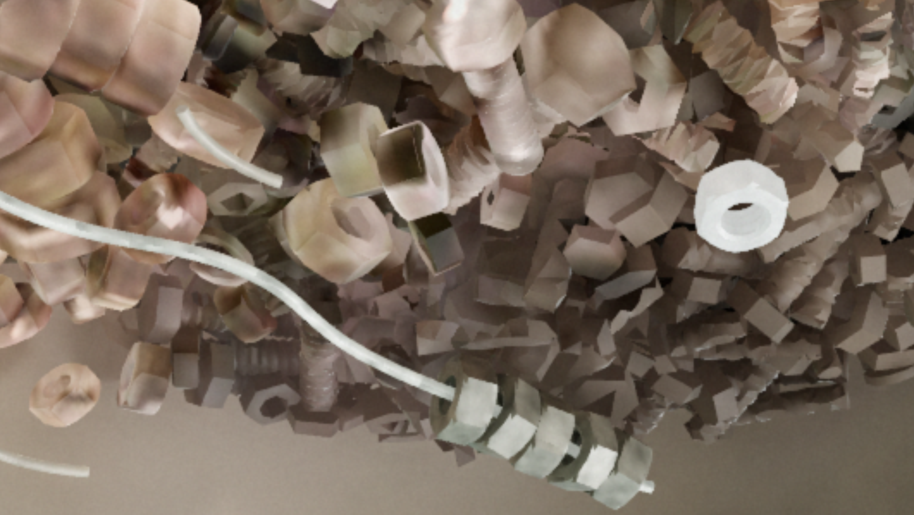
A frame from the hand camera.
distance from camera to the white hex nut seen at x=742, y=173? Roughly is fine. 8 inches
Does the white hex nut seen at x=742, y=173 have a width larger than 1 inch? no
